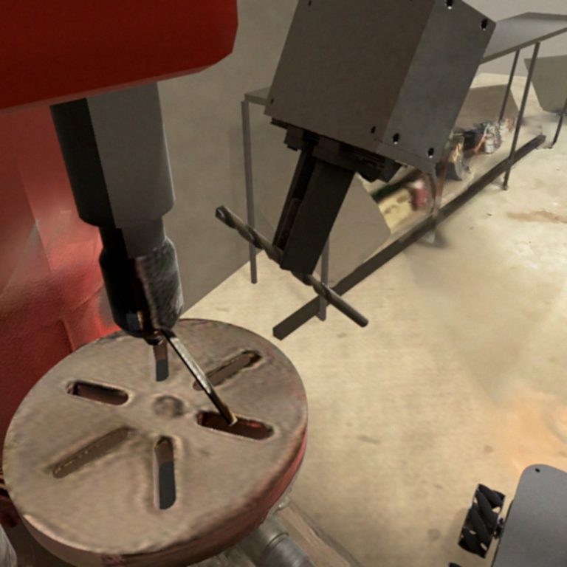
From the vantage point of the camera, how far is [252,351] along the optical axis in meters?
0.405

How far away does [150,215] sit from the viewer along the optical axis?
25.7 centimetres

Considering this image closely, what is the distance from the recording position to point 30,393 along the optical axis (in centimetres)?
37.3

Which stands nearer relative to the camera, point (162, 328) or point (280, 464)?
point (162, 328)

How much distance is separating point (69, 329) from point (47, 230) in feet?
0.515

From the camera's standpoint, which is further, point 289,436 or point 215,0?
point 289,436

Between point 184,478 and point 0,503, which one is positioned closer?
point 184,478

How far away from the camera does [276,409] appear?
356 mm

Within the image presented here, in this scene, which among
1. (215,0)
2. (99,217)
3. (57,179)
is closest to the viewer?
(215,0)

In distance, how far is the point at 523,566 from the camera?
1162 millimetres

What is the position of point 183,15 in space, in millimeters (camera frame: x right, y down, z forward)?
(-36, -96, 188)

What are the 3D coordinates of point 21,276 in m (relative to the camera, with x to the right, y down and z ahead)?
(-0.335, -0.009, 0.669)

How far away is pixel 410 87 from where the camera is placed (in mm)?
266

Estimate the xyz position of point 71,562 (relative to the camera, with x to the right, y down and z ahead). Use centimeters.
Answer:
(-11.9, 15.6, 29.3)

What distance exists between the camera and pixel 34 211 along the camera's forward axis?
650 millimetres

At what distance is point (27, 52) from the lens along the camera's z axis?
0.518ft

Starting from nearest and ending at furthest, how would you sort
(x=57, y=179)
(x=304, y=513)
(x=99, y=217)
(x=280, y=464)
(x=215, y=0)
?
(x=215, y=0)
(x=99, y=217)
(x=280, y=464)
(x=304, y=513)
(x=57, y=179)

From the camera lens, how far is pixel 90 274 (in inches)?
30.08

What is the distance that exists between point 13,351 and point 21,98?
63.1cm

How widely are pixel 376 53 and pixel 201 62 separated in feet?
0.399

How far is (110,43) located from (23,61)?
0.029 m

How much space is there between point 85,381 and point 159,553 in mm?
149

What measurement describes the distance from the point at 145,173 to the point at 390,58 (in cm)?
14.1
